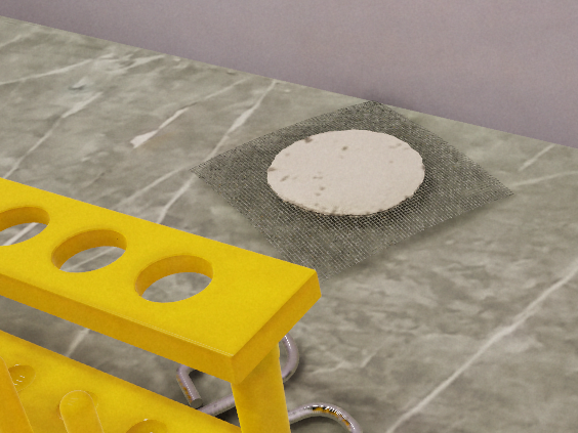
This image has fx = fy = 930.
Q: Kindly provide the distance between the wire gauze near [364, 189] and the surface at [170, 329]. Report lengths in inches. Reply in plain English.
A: Just about 9.0 in.
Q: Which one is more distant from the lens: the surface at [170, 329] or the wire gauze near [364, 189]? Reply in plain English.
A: I'd go with the wire gauze near [364, 189].
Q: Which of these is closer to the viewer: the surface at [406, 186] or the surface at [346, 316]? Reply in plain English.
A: The surface at [346, 316] is nearer the lens.
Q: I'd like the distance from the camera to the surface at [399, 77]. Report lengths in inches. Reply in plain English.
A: The surface at [399, 77] sits about 20.6 in away.
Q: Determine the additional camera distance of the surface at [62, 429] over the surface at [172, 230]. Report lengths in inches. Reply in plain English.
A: About 1.8 in.
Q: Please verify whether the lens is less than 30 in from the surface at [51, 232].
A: Yes.
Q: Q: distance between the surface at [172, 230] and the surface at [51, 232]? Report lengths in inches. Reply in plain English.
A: About 1.5 in.
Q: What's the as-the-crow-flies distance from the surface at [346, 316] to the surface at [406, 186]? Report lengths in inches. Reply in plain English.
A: Close to 3.5 in.
